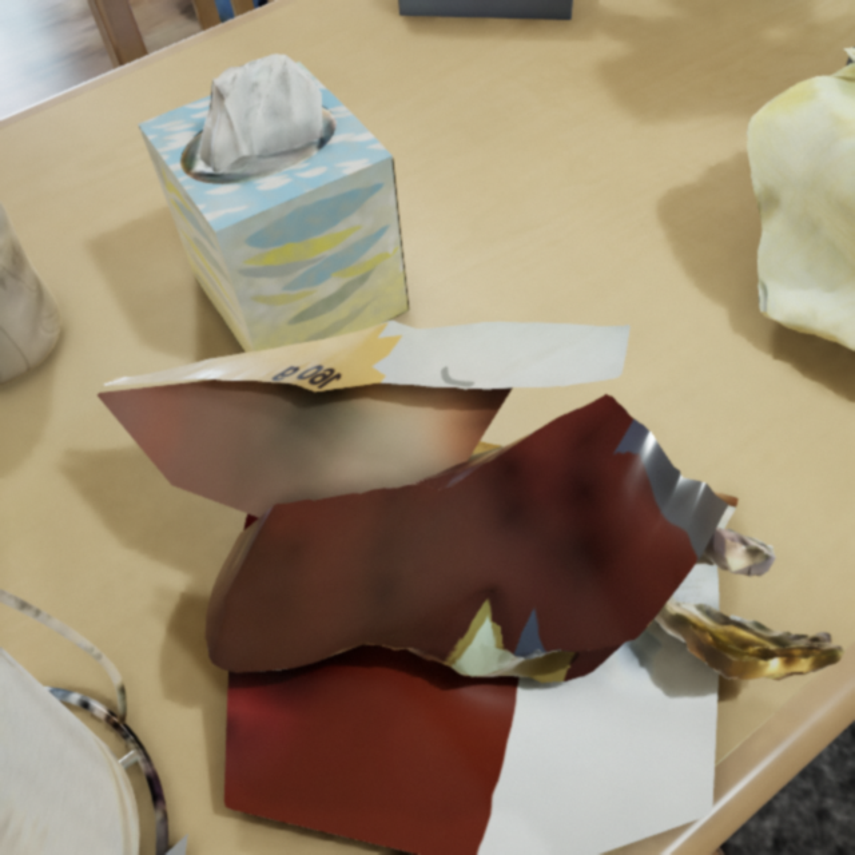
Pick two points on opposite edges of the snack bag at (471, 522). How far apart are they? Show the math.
Physical span ≈ 15.8 cm
Edge pixels: (470, 675), (473, 323)
Span in the image = √((473 − 470)² + (675 − 323)²) = 352 px
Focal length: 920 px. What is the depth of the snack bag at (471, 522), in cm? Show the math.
Depth = focal length × physical span ÷ span in the image = 920 × 15.8 ÷ 352 = 41.3 cm
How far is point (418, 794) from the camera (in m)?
0.418
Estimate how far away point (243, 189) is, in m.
0.507
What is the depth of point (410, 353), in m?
0.425
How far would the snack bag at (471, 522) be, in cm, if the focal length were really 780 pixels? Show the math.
Depth = focal length × physical span ÷ span in the image = 780 × 15.8 ÷ 352 = 35.0 cm
